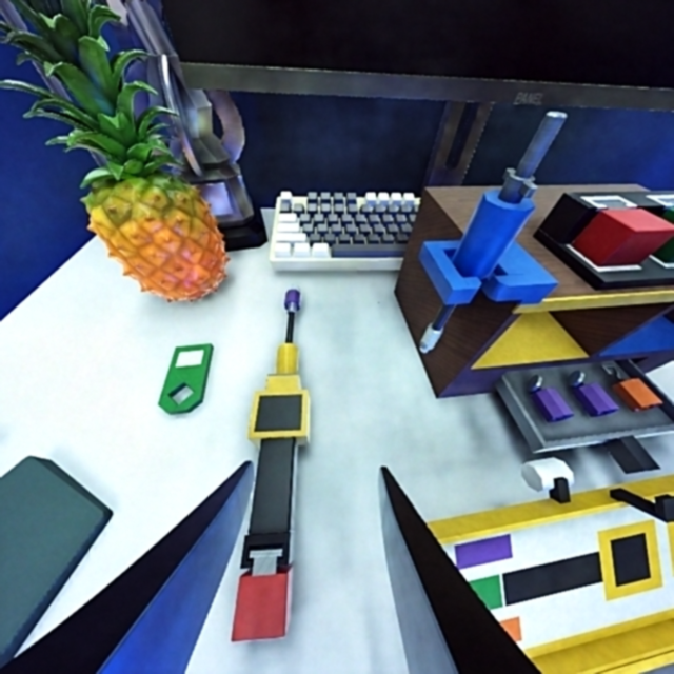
(1) Work out how far the red block at pixel [260, 602] is from the camera's viewpoint. Give it in cm. Tell me briefly.
Solution: The red block at pixel [260, 602] sits about 12.1 cm away.
(2) Order the black rack at pixel [577, 203] and the point at [237, 178] by distance to the camera: which is closest? Tell me briefly.
Solution: That would be the black rack at pixel [577, 203].
(3) Using depth, how far is the point at [191, 310] from the red block at pixel [260, 602] in cm? Tell me briefly.
Solution: Just about 26.2 cm.
(4) Of the two, the point at [407, 141] and the point at [334, 61], which one is farther back? Tell me briefly.
Solution: The point at [407, 141], I'd say.
(5) What's the camera depth reading for the point at [334, 257] in cm? Tell me briefly.
Solution: Roughly 30.5 cm from the viewpoint.
(6) Is the point at [191, 310] nearer the camera than the point at [300, 37] is? Answer yes or no.
Solution: no
(7) What's the range from the camera to the point at [649, 44] in cm? Tell me briefly.
Solution: Roughly 20.0 cm.
